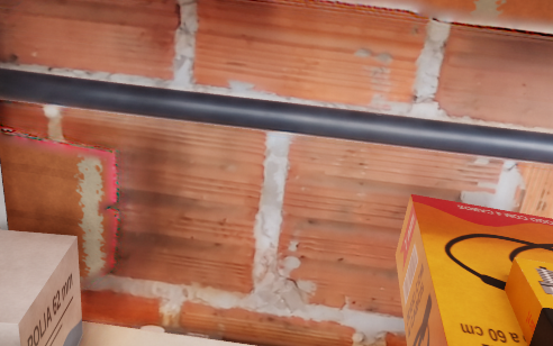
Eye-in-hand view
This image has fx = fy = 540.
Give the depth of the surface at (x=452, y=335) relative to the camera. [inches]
about 9.2 inches
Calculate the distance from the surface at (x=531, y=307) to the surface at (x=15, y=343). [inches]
about 12.2 inches
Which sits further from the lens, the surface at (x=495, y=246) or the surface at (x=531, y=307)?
the surface at (x=495, y=246)
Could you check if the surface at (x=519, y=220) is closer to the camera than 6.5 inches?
no
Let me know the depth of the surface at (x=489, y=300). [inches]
about 10.4 inches
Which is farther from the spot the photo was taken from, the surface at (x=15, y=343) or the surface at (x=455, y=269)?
the surface at (x=15, y=343)
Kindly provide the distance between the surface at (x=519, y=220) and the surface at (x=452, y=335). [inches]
about 6.7 inches
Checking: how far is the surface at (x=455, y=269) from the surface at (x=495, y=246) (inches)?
about 1.9 inches
